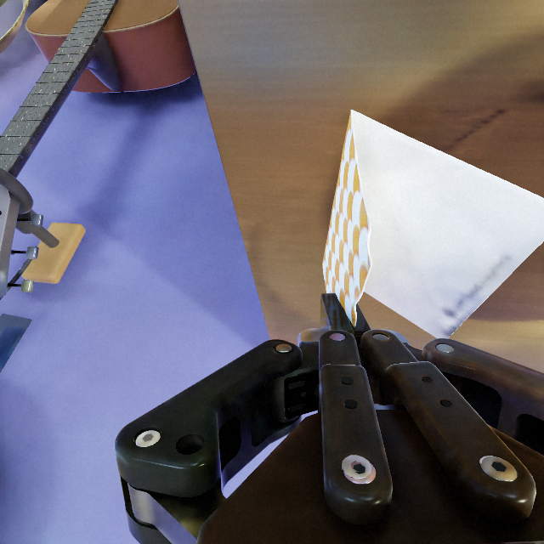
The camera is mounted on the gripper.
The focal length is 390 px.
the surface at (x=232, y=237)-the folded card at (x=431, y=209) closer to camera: The folded card at (x=431, y=209).
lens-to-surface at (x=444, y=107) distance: 16.3 centimetres.
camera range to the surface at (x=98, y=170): 70.8 centimetres.
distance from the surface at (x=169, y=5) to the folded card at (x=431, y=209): 69.7 centimetres.
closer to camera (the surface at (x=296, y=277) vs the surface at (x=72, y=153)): The surface at (x=296, y=277).
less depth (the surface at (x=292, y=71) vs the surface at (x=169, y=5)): The surface at (x=292, y=71).
